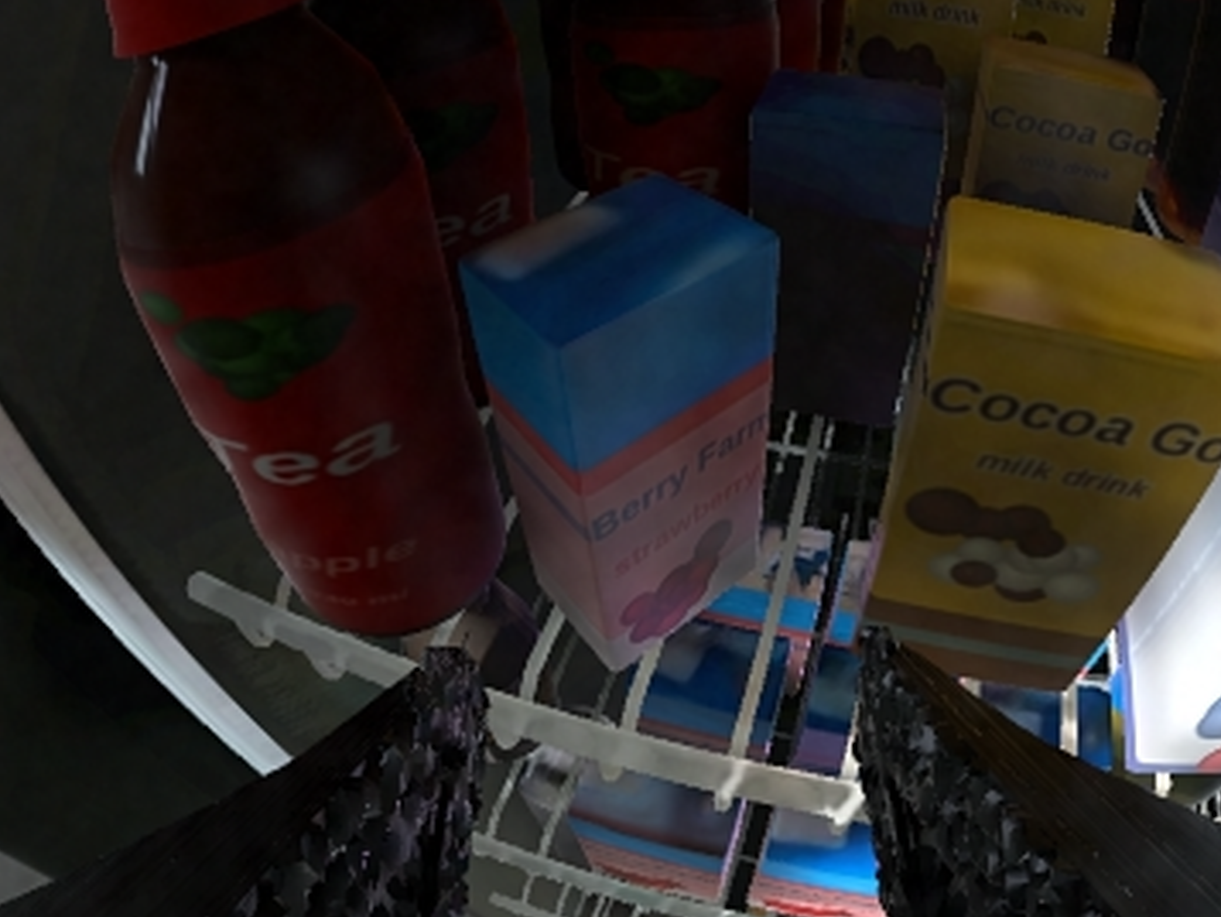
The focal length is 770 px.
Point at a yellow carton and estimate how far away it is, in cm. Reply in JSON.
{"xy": [1051, 429], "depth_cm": 9.1}
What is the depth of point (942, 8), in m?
0.192
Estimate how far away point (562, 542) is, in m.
0.124
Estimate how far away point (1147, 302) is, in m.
0.084
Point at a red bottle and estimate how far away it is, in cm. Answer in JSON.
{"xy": [357, 494], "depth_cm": 11.6}
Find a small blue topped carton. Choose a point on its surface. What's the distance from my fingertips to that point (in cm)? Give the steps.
Where the fingertips would meet: pixel (666, 681), depth ~ 9.6 cm
Small blue topped carton: pixel (624, 494), depth ~ 11.1 cm
Ahead = object depth - fingertip depth = 11.1 - 9.6 = 1.5 cm
Right of the fingertips ~ -0.6 cm
Down from the fingertips ~ -2.3 cm
Total distance = sqrt(ahead**2 + right**2 + down**2) = sqrt(1.5**2 + (-0.6)**2 + (-2.3)**2) = 2.8 cm
